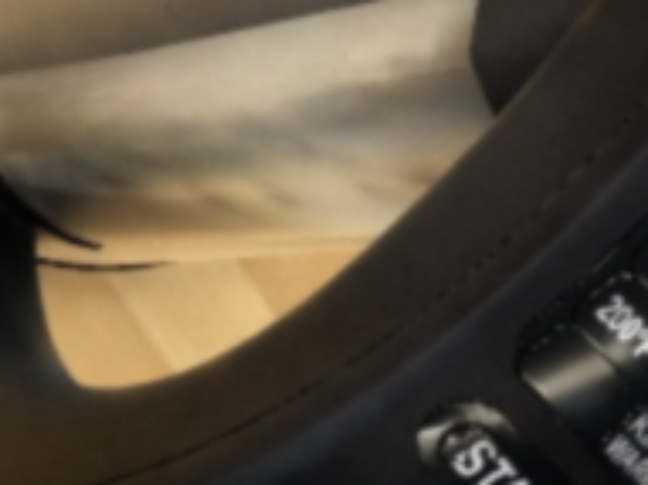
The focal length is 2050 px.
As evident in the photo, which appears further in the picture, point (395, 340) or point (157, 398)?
point (157, 398)

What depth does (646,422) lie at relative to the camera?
205mm

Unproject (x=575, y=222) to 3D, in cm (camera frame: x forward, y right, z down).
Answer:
(19.7, 2.4, -0.2)

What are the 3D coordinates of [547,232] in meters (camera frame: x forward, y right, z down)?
(0.197, 0.022, -0.001)

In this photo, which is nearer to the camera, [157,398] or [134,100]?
[157,398]

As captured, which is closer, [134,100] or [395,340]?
[395,340]

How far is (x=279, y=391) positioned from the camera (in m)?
0.210

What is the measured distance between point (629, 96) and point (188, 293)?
216mm

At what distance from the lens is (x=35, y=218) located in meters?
0.320

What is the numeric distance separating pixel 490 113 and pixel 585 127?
35 millimetres

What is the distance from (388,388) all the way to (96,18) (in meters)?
0.104

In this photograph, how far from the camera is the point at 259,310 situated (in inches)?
16.53

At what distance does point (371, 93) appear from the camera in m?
0.249

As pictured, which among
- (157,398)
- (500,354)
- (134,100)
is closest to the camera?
(500,354)

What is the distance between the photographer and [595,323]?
198mm

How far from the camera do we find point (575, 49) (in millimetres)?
215

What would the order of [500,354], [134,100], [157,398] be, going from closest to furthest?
[500,354]
[157,398]
[134,100]

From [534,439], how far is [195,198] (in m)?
0.096

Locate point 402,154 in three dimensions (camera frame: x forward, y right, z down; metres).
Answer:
(0.252, 0.010, -0.011)

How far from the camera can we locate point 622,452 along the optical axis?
0.206 m

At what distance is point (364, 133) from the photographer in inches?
9.99

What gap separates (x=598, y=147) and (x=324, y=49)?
0.063 m

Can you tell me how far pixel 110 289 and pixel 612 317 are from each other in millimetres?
210
